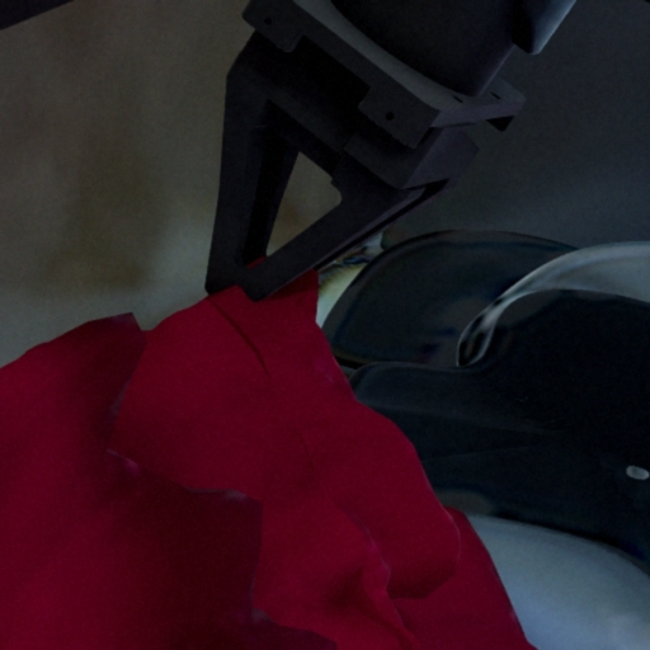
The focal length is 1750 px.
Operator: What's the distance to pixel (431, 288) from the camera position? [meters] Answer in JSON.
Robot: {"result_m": 1.031}
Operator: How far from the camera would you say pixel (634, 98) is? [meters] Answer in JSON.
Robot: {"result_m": 1.180}
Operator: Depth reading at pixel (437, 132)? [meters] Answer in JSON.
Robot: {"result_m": 0.495}
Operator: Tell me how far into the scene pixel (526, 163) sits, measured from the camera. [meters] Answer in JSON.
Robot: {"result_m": 1.209}
